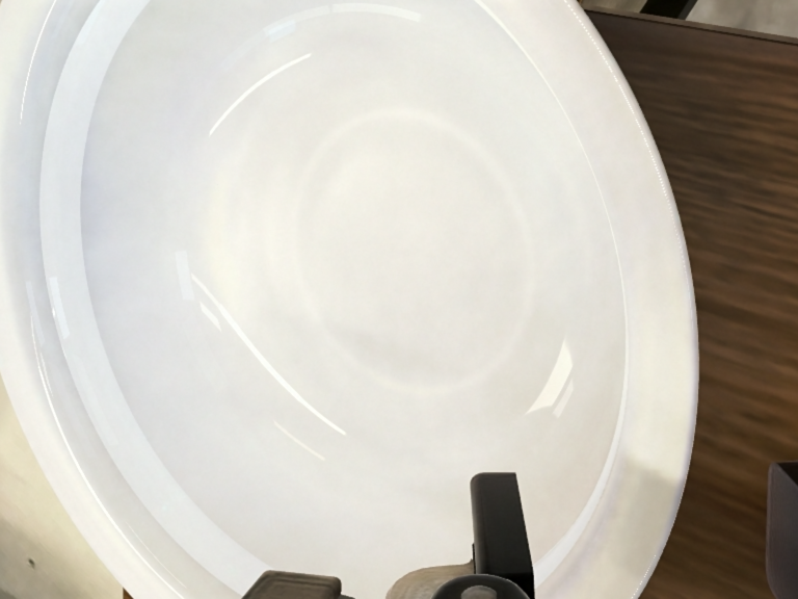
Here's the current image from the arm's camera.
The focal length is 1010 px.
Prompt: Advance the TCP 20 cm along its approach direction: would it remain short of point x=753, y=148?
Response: No

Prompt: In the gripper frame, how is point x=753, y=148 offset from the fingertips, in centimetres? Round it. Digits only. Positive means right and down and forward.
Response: (4, -5, 8)

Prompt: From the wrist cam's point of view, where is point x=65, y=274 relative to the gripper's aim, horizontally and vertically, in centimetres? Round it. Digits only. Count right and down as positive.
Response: (-14, -1)

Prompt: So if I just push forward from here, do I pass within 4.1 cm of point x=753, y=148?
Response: No

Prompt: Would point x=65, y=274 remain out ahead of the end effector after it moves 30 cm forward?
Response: No

